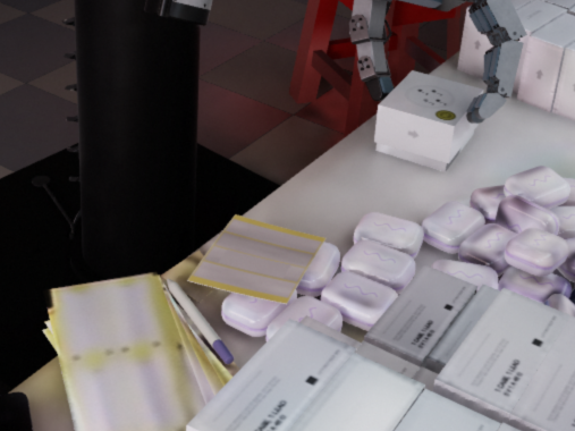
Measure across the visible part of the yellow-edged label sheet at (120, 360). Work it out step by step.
Actual span ≈ 9.4 cm
Edge pixels: (62, 373), (183, 346)
Span in pixels = √((183 − 62)² + (373 − 346)²) = 124 px
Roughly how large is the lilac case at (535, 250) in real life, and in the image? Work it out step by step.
Actual span ≈ 5.4 cm
Edge pixels: (509, 240), (563, 262)
Span in pixels = √((563 − 509)² + (262 − 240)²) = 58 px
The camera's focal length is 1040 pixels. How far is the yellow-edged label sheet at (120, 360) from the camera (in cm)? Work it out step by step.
Depth = focal length × actual span ÷ span in pixels = 1040 × 9.4 ÷ 124 = 78.8 cm
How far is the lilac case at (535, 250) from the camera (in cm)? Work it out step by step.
Depth = focal length × actual span ÷ span in pixels = 1040 × 5.4 ÷ 58 = 96.8 cm
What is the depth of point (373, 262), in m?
0.931
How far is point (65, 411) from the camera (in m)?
0.774
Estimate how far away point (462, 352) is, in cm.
61.4
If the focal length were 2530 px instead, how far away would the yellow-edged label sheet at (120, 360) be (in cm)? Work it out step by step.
Depth = focal length × actual span ÷ span in pixels = 2530 × 9.4 ÷ 124 = 191.8 cm
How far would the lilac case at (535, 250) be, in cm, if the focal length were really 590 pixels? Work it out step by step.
Depth = focal length × actual span ÷ span in pixels = 590 × 5.4 ÷ 58 = 54.9 cm
